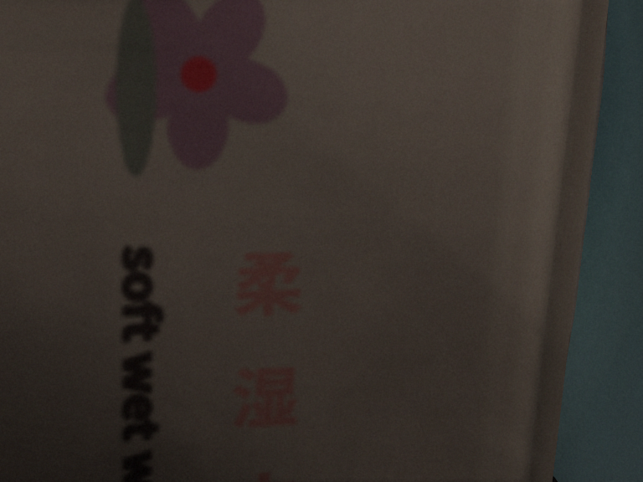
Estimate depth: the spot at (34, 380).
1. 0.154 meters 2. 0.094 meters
2. 0.094 meters

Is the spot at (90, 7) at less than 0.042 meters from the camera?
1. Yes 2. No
2. No

